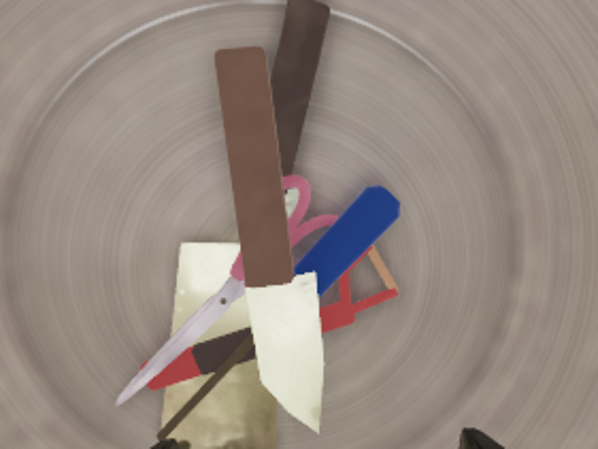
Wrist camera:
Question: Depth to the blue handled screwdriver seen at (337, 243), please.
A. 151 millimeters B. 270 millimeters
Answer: B. 270 millimeters

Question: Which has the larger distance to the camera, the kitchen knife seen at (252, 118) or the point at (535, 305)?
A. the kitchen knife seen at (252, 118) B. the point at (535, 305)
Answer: B. the point at (535, 305)

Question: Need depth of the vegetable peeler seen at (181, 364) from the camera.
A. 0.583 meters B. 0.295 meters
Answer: B. 0.295 meters

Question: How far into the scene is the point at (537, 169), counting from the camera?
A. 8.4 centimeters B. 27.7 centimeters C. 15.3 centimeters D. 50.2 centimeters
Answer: B. 27.7 centimeters

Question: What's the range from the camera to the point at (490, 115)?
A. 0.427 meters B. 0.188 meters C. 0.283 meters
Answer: C. 0.283 meters

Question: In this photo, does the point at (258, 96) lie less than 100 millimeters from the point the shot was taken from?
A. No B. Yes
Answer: A. No

